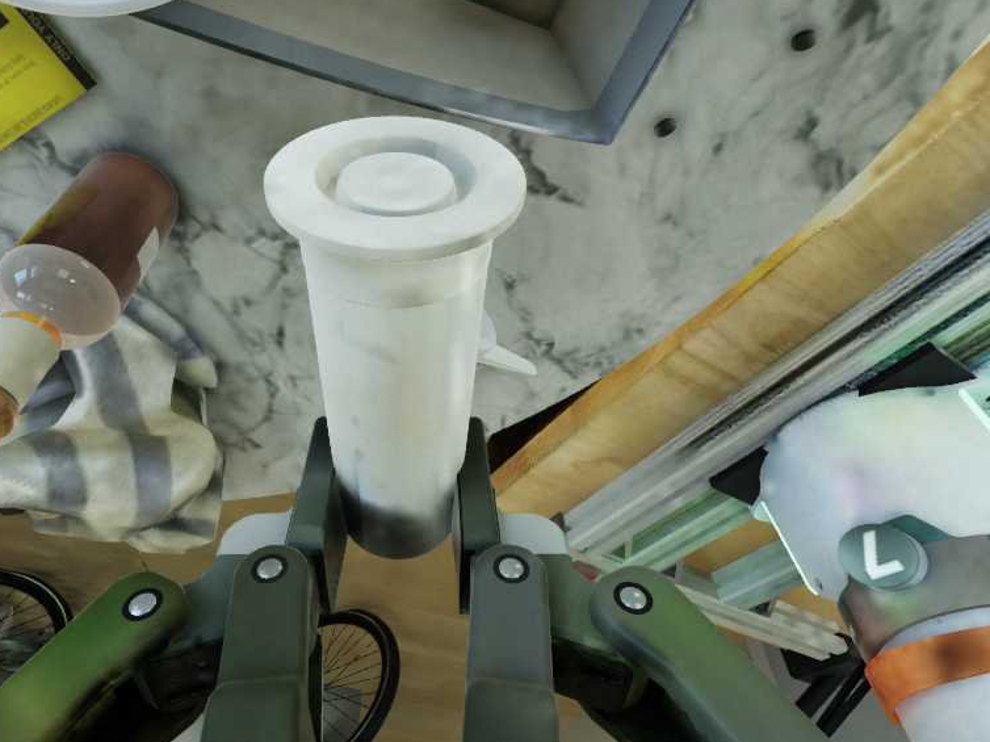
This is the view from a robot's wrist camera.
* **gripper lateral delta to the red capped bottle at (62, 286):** left: 14 centimetres
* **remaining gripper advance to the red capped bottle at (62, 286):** 11 centimetres
